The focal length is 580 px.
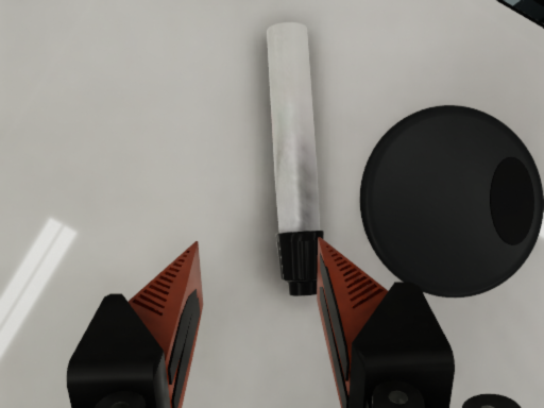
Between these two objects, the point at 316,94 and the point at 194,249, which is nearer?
the point at 194,249

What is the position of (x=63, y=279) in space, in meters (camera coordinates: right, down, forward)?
(-0.090, 0.033, 0.248)

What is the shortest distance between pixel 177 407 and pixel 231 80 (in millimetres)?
154

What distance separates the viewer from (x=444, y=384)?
13.5 cm

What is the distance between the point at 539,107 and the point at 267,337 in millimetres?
171

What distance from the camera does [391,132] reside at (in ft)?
0.879

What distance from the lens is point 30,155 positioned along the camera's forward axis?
0.250m

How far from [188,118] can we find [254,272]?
7.5 centimetres

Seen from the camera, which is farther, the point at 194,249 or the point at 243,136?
the point at 243,136

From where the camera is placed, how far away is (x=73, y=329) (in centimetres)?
24.8

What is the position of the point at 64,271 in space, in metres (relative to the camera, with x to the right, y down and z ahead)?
(-0.089, 0.029, 0.249)

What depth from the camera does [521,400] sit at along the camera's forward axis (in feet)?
0.889

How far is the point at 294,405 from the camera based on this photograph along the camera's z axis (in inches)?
10.15

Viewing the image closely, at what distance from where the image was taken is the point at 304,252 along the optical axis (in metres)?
0.240

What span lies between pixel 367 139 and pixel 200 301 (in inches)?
4.61

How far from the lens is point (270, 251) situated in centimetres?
26.0

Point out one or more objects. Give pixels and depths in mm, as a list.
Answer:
- black-capped marker [292,65]: 246 mm
- black round disc [426,239]: 266 mm

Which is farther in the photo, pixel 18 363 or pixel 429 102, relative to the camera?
pixel 429 102
